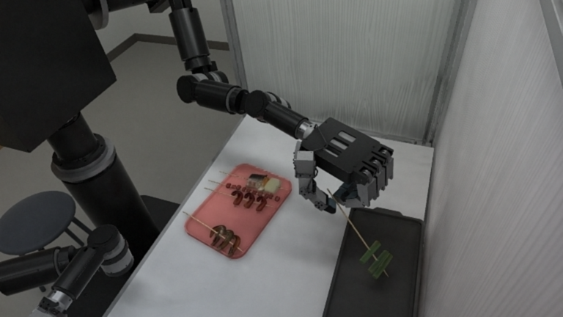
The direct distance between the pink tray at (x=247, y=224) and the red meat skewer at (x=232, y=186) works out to 146 mm.
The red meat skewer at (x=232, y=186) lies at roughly 1143 mm from the camera.
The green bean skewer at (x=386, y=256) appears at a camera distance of 790 mm.
